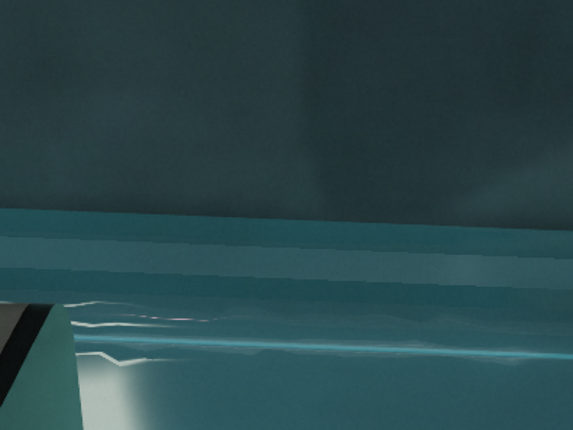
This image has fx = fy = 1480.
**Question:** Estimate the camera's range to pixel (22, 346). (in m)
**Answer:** Pixel (22, 346) sits about 0.087 metres away.

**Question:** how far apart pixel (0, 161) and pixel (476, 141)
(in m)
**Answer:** The distance is about 0.040 metres.

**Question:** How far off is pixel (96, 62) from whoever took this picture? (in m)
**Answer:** About 0.123 metres from the camera.

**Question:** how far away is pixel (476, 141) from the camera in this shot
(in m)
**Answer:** Roughly 0.123 metres from the viewpoint.

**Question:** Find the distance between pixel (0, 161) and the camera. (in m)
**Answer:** I'd say 0.127 metres.

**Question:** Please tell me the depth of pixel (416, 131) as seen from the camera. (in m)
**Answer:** Roughly 0.123 metres.

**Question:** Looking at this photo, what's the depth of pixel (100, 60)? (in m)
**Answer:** It's 0.123 metres away.

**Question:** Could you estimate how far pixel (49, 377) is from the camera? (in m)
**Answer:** Estimated at 0.091 metres.

